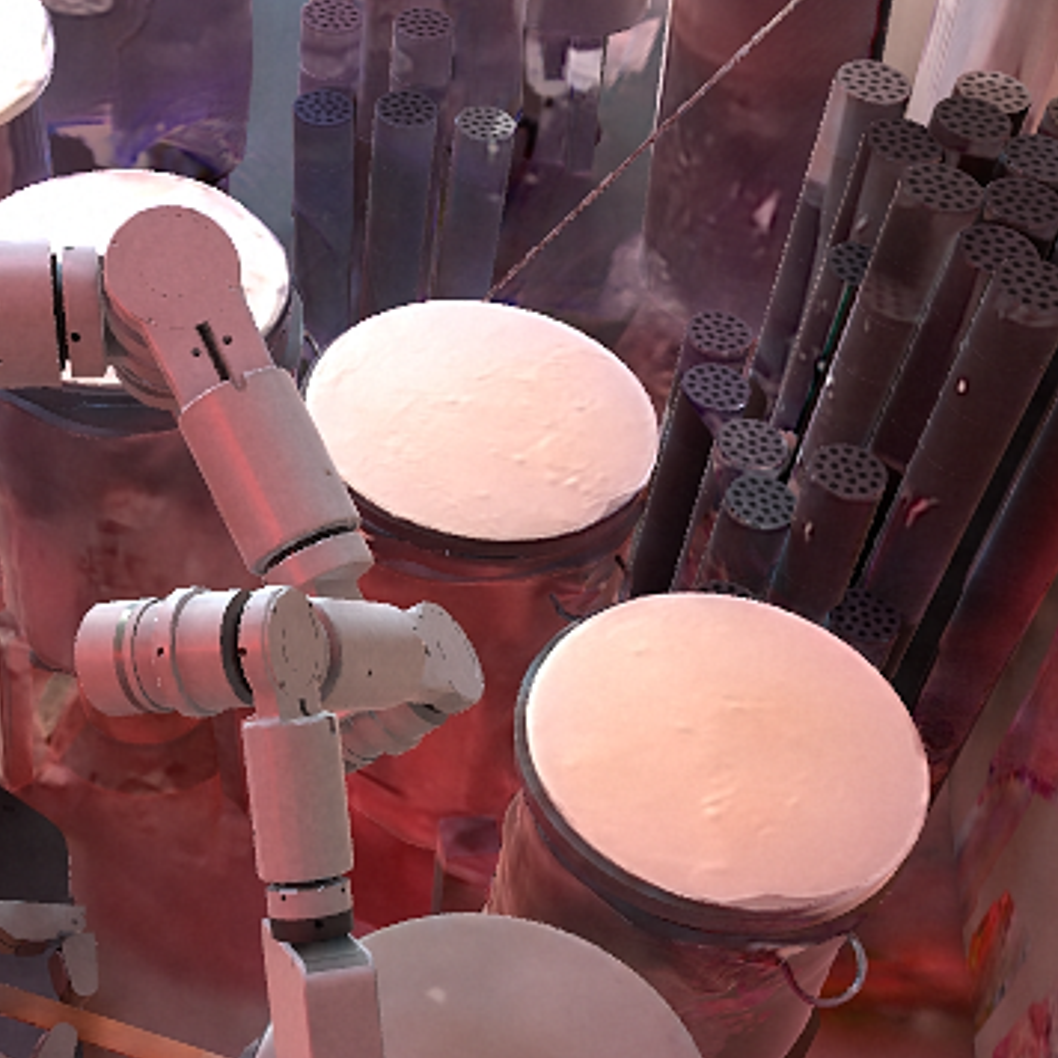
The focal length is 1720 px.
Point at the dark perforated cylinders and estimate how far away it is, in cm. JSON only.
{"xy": [827, 313], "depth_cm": 202.1}
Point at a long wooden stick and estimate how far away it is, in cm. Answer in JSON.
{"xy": [144, 1050], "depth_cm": 132.9}
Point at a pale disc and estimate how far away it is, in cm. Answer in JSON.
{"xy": [384, 399], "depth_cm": 187.4}
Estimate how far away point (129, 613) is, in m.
0.968
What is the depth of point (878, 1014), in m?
2.412
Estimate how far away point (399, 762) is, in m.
2.093
